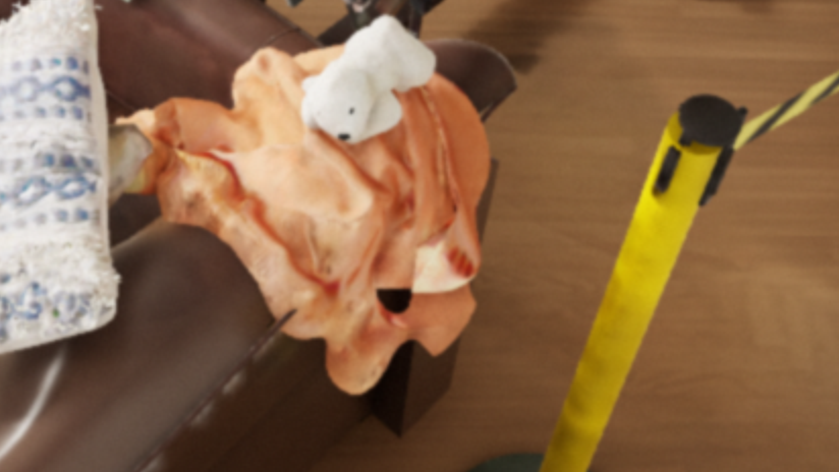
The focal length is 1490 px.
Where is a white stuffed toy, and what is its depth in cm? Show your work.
Location: (355, 110)
Opposite edges: (340, 57), (399, 121)
Apparent span = √((399 − 340)² + (121 − 57)²) = 87 px
Physical span ≈ 9.4 cm
Depth = focal length × physical span ÷ apparent span = 1490 × 9.4 ÷ 87 = 161.0 cm
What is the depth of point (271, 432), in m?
1.998
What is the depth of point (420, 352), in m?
2.223
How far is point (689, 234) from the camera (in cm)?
281.5
